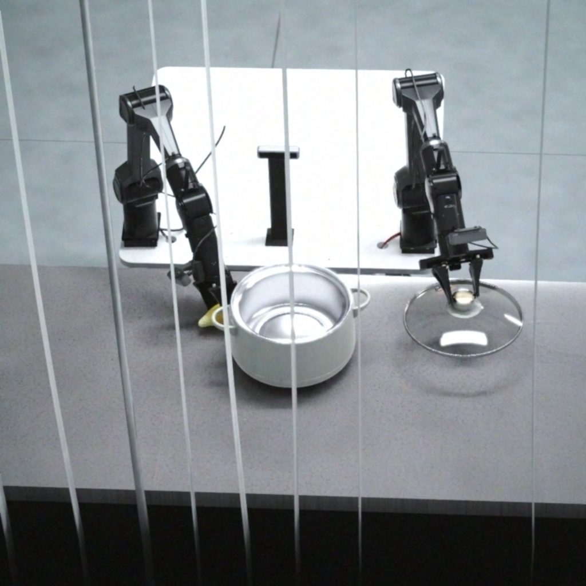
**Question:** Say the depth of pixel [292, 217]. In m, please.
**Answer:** Maybe 5.00 m.

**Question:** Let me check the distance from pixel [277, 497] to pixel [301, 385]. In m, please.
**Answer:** About 0.27 m apart.

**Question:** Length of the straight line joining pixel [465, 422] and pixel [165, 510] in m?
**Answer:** Best guess: 0.59 m.

